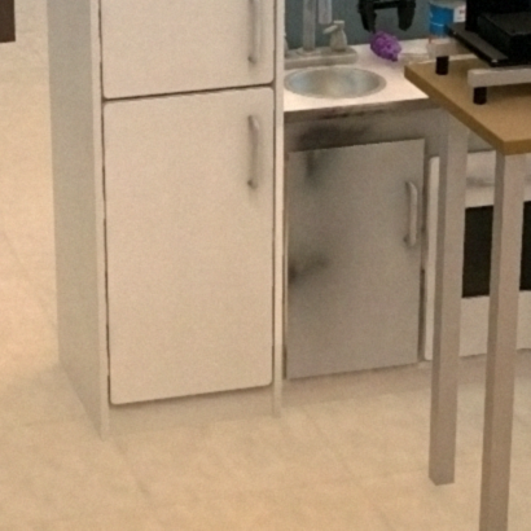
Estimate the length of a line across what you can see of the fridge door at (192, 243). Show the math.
True size ≈ 26.2 cm
Edge pixels: (104, 246), (273, 242)
Size in the image = √((273 − 104)² + (246 − 242)²) = 169 px
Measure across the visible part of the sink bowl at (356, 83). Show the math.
True size ≈ 5.0 cm
Edge pixels: (335, 66), (335, 98)
Size in the image = 98 − 66 = 32 px
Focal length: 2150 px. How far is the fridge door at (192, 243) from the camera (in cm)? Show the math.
Depth = focal length × true size ÷ size in the image = 2150 × 26.2 ÷ 169 = 333.3 cm
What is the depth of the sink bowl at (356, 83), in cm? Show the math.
Depth = focal length × true size ÷ size in the image = 2150 × 5.0 ÷ 32 = 335.9 cm
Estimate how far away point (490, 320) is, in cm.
287.4
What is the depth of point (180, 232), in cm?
321.1
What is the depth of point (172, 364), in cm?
328.6
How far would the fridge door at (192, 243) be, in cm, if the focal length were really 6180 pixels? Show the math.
Depth = focal length × true size ÷ size in the image = 6180 × 26.2 ÷ 169 = 958.1 cm
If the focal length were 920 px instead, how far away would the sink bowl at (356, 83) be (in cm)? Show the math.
Depth = focal length × true size ÷ size in the image = 920 × 5.0 ÷ 32 = 143.8 cm
